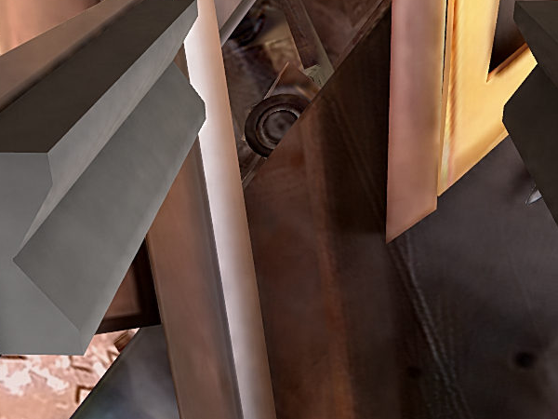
<question>How far into the scene is the surface at (365, 197), counting from the camera in m?</question>
<answer>0.28 metres</answer>
<question>Does the surface at (279, 383) fall at a range of less than 0.6 metres from the camera? Reply YES or NO.</question>
<answer>YES</answer>
<question>Give me the depth of the surface at (198, 108). (in m)</question>
<answer>0.12 metres</answer>
<question>Measure the surface at (198, 108) to the surface at (546, 29), straight line. (in m)</question>
<answer>0.05 metres</answer>
<question>Taking the surface at (546, 29) as the closer one, how much farther is the surface at (425, 383) in m?</question>
<answer>0.20 metres</answer>
<question>what is distance of the surface at (338, 128) to the camera
(in m)</question>
<answer>0.27 metres</answer>
<question>Give the depth of the surface at (167, 155) relative to the camera. (in m)</question>
<answer>0.10 metres</answer>
